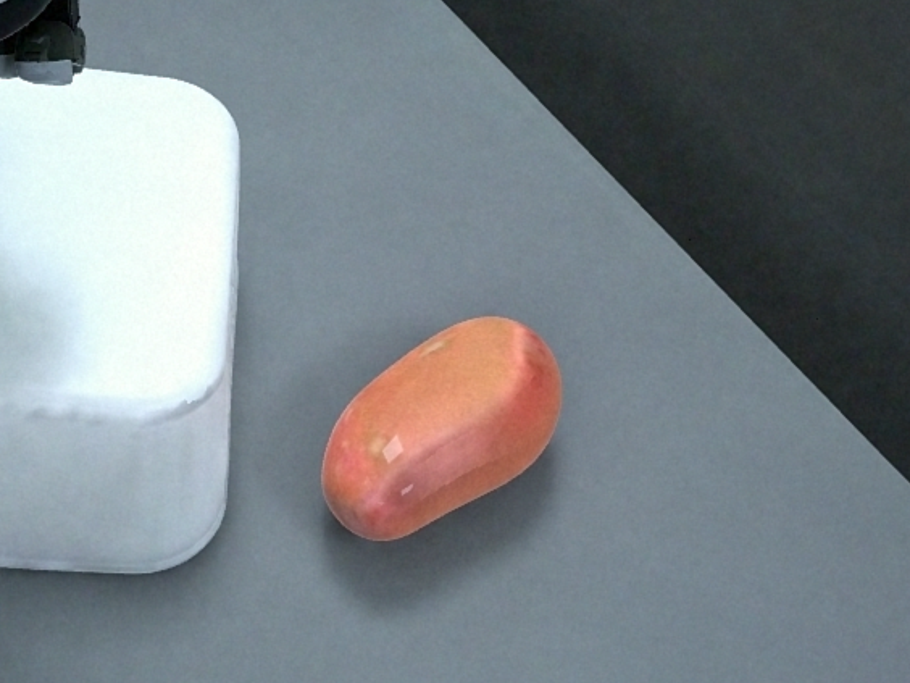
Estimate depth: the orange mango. 96.4 centimeters
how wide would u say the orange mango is 6.6 centimeters
